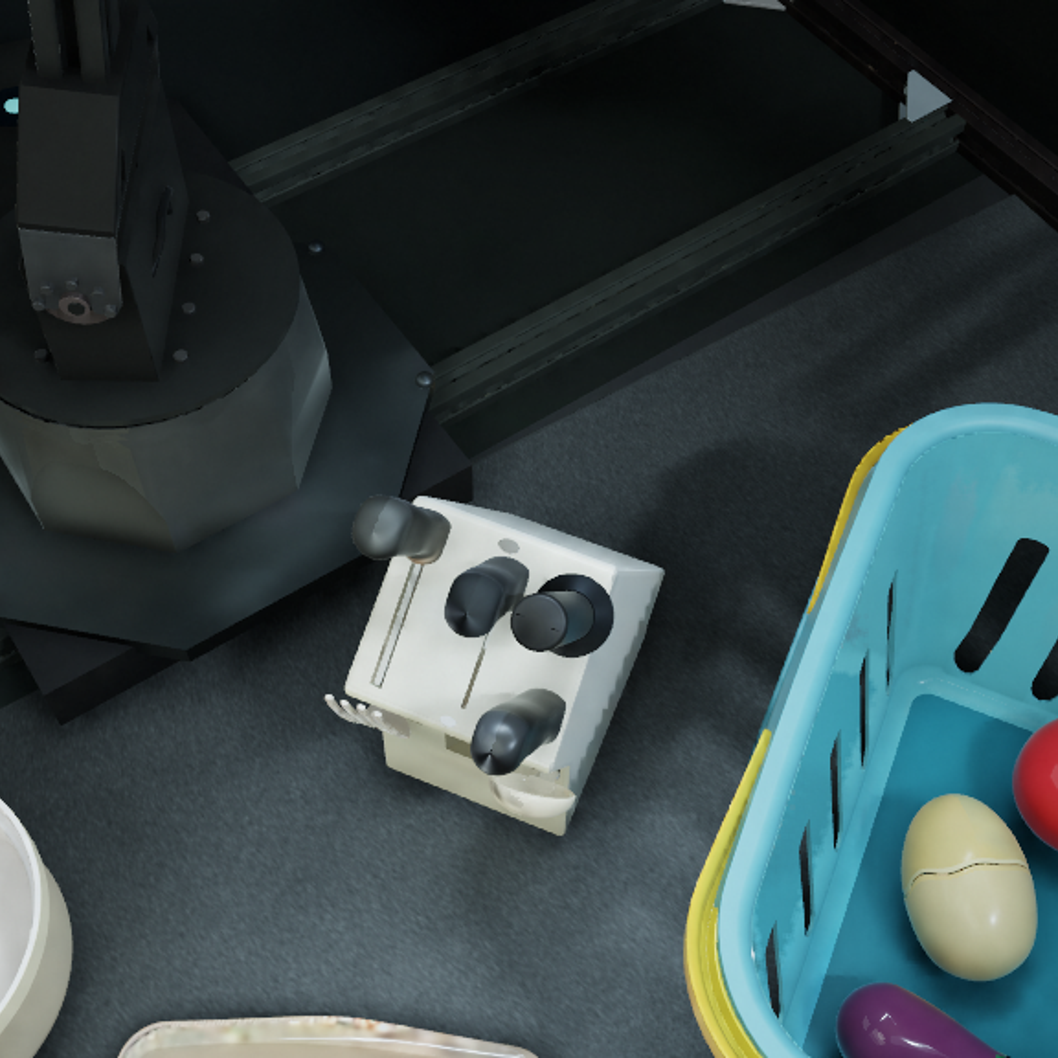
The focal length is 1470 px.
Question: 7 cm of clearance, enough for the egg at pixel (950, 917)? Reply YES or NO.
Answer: YES.

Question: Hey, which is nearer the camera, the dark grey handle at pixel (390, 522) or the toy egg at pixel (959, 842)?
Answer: The dark grey handle.

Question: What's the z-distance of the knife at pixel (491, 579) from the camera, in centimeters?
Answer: 39.1 cm.

